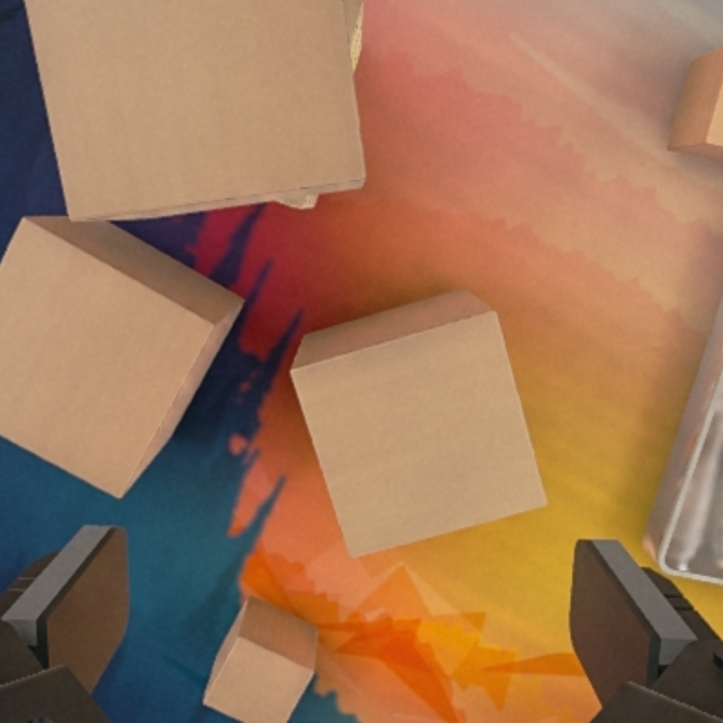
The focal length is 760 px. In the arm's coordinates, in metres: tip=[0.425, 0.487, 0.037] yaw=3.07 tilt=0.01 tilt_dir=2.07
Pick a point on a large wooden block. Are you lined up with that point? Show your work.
Large wooden block: at (396, 435)
Going straight down, the gripper lands at: (350, 456)
Gap right in the picture ~ 0.013 m
Gap up in the picture ~ 0.007 m
Picture right, in the arm's axes = (cos(yaw), sin(yaw)) = (cos(3.07), sin(3.07)) = (-0.997, 0.072)
Picture up, in the arm's axes = (-sin(yaw), cos(yaw)) = (-0.072, -0.997)
Move = gap right * picture right + gap up * picture up = 0.013 * (-0.997, 0.072) + 0.007 * (-0.072, -0.997) = (-0.013, -0.006) m
New position = tip + move = (0.425, 0.487) + (-0.013, -0.006) = (0.412, 0.481) m
Length of the move = sqrt((-0.013)**2 + (-0.006)**2) = 0.014 m
Lined up (within 0.02 m)? 0.014 < 0.02, so yes
